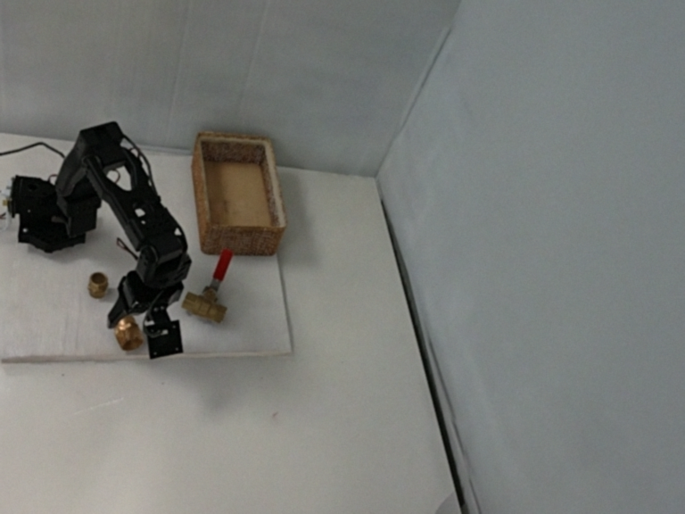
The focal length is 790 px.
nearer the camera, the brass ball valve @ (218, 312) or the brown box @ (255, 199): the brass ball valve
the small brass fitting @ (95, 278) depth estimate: 43 in
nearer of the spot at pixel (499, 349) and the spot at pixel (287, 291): the spot at pixel (499, 349)
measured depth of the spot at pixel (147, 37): 45 in
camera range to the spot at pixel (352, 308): 48 in
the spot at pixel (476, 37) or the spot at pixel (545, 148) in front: the spot at pixel (545, 148)
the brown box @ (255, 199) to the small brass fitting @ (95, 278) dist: 12 in
